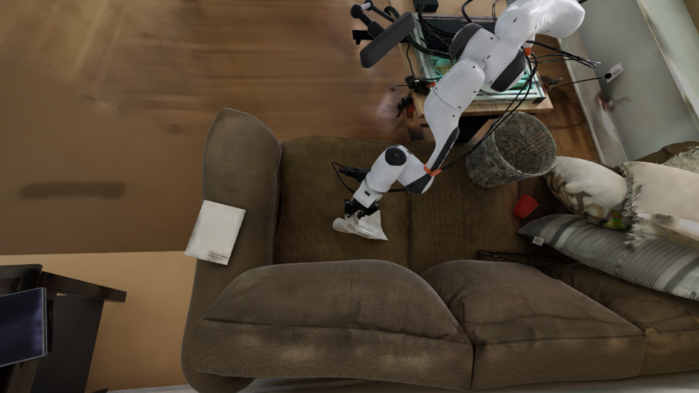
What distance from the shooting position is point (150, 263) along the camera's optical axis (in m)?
1.632

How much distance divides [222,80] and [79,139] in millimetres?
836

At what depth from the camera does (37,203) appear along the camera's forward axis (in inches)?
65.33

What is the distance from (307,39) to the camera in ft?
7.636

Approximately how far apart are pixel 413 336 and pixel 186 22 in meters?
2.402

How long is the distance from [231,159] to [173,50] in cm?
147.2

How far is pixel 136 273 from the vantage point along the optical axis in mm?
1605

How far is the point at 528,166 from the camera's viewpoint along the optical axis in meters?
1.428

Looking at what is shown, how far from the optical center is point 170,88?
6.621 feet

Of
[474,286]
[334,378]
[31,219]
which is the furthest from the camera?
[31,219]

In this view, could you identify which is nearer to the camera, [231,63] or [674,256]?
[674,256]

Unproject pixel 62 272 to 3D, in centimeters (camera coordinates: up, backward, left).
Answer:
(-35.6, -156.0, 134.3)

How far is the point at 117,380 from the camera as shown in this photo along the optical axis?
143.6cm

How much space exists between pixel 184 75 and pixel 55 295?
144.2cm

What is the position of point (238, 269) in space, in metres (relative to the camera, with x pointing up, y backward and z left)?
(-0.218, -1.001, 0.333)

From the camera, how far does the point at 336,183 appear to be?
1.414 metres

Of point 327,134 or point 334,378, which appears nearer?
point 334,378
